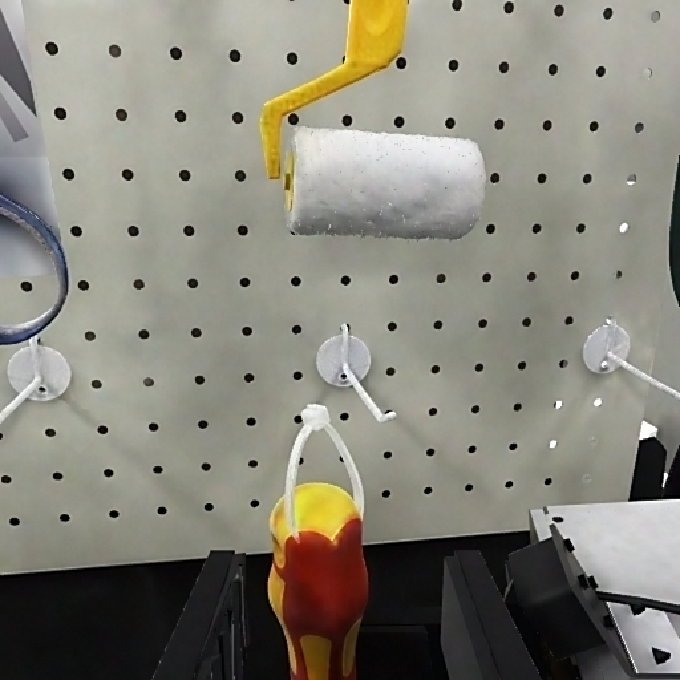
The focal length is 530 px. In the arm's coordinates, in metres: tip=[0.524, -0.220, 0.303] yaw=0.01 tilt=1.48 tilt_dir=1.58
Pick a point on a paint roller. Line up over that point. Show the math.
Paint roller: pixel (385, 187)
Going straight down, the gripper lands: below the picture
Offset right in the picture ≈ 0.016 m
Offset up in the picture ≈ 0.099 m
Picture right, in the arm's axes = (cos(yaw), sin(yaw)) = (cos(0.01), sin(0.01)) = (1.000, 0.010)
Picture up, in the arm's axes = (-sin(yaw), cos(yaw)) = (-0.010, 1.000)
Move = offset right × picture right + offset up × picture up = 0.016 × (1.000, 0.010) + 0.099 × (-0.010, 1.000) = (0.015, 0.099) m
Goal = tip + move = (0.524, -0.220) + (0.015, 0.099) = (0.539, -0.121) m
Distance to move = √(0.015² + 0.099²) = 0.100 m
Lined up before moving (within 0.02 m)? 0.100 ≥ 0.02, so no
